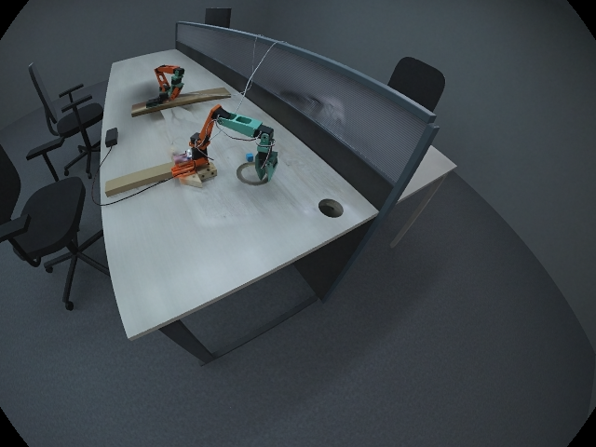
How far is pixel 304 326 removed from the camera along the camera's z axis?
3.827 feet

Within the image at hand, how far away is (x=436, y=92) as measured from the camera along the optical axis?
1518mm

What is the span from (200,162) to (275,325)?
0.84 m

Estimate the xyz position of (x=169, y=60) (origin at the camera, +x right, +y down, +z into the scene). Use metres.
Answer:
(-1.141, -1.448, 1.592)

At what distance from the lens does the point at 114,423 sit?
610mm

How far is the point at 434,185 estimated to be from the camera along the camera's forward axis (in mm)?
1178

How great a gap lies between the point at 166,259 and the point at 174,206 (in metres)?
0.17

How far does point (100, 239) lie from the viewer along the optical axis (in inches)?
47.76

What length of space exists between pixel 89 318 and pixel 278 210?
1251mm

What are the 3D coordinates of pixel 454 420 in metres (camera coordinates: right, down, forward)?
(0.914, 1.147, 0.852)

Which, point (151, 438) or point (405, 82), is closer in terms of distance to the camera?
point (151, 438)

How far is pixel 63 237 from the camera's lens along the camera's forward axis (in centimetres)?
69.2

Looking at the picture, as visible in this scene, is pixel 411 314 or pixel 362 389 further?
pixel 411 314

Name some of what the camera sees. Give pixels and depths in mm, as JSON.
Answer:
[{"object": "grey ring", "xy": [261, 182], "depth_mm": 661}]

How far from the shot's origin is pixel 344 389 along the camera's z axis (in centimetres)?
97.2

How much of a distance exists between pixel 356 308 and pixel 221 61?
1715 mm

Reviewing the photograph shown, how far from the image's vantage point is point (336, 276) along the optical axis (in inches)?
41.83

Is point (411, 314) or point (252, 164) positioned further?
point (411, 314)
